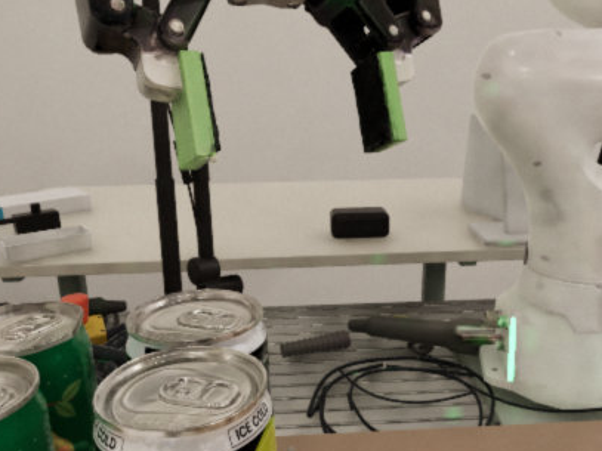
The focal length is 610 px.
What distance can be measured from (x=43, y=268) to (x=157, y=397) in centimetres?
84.1

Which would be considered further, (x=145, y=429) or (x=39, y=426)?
(x=39, y=426)

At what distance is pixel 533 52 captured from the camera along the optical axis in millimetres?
562

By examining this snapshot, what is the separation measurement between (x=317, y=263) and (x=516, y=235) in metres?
0.334

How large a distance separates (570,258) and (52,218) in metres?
0.897

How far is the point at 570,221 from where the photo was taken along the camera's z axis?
600mm

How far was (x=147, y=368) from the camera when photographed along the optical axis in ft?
0.709

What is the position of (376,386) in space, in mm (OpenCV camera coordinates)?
(93, 198, 741)

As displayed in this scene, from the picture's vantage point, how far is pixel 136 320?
25.5 cm

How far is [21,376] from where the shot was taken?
22.7 centimetres

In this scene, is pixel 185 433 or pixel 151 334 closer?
pixel 185 433

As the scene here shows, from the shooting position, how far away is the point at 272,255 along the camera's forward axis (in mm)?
972

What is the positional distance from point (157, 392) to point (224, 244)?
0.840 meters

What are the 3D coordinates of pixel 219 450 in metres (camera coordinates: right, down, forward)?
(-0.023, 0.065, 0.177)

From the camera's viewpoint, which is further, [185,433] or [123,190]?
[123,190]

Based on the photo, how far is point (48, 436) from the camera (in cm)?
21.5

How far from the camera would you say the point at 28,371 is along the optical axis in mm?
224
